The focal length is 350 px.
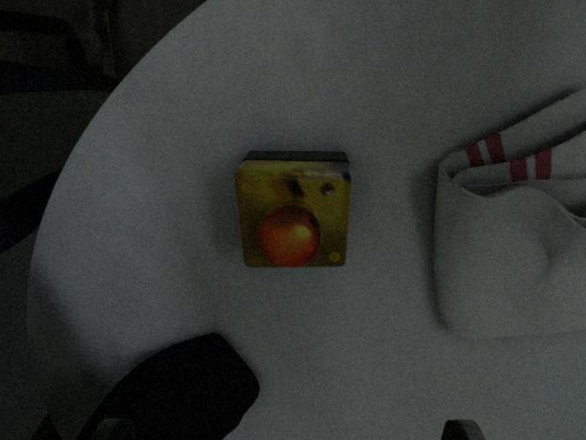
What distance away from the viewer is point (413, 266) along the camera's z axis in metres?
0.307

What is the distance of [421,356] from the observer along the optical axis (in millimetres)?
351

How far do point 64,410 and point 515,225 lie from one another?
48.4cm

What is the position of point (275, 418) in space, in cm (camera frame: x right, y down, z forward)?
(-2.0, 22.3, 39.2)

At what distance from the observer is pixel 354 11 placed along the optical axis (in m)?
0.225

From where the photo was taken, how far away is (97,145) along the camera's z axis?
262 millimetres

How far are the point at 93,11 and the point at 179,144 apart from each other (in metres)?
0.744

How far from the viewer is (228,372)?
343mm

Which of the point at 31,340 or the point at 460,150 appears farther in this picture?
the point at 31,340

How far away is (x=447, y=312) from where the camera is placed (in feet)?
1.005

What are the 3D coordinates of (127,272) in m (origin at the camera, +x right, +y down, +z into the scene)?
(-0.147, 0.046, 0.309)

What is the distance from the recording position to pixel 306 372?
361 mm

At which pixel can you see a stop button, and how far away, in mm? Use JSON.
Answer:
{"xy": [293, 219], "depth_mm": 195}

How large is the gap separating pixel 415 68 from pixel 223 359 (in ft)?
0.986

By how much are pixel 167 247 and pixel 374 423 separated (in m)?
0.303

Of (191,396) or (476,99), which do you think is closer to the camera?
(476,99)

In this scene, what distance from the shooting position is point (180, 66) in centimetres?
23.9

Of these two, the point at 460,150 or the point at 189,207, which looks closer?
the point at 460,150
